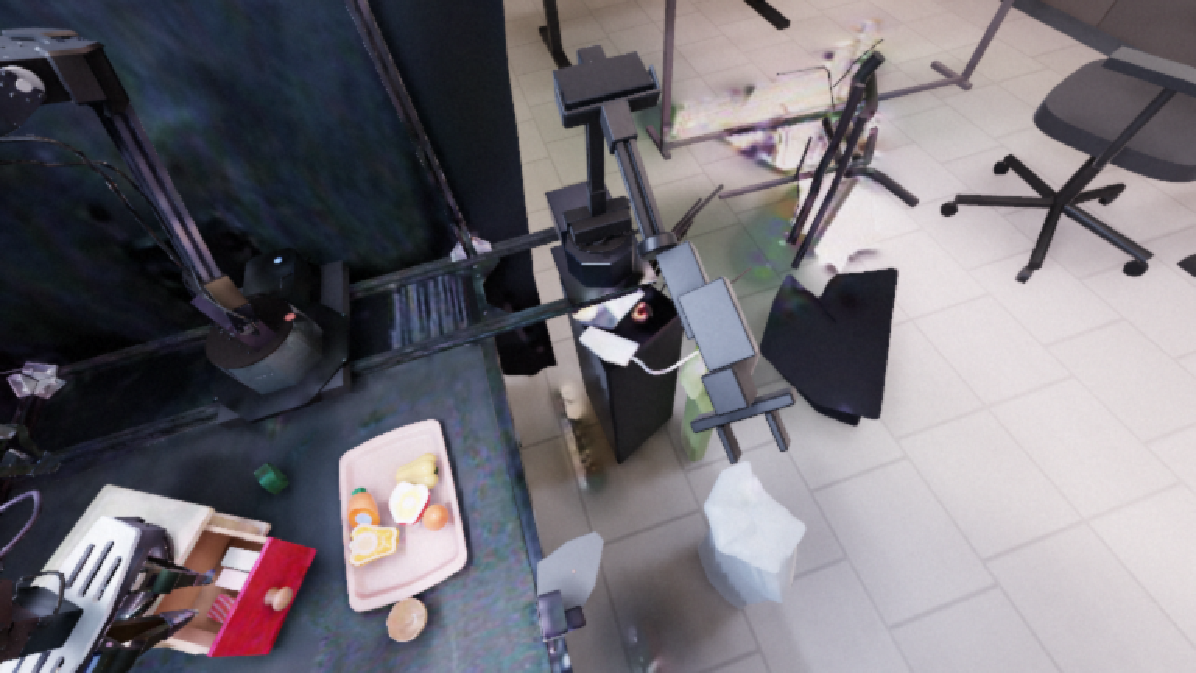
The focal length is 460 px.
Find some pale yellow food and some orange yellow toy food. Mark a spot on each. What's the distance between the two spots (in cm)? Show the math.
Pale yellow food: at (427, 472), depth ≈ 62.7 cm
Orange yellow toy food: at (372, 546), depth ≈ 58.5 cm
Difference across the image ≈ 9.5 cm
Depth difference = 62.7 − 58.5 = 4.2 cm
Total distance = √(difference across the image² + depth difference²) = √(9.5² + 4.2²) = 10.4 cm
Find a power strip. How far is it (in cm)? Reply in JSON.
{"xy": [620, 349], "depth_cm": 91.0}
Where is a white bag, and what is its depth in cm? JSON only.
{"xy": [734, 560], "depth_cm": 84.8}
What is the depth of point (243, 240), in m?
0.782
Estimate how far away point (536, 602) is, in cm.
54.6
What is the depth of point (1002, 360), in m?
1.490
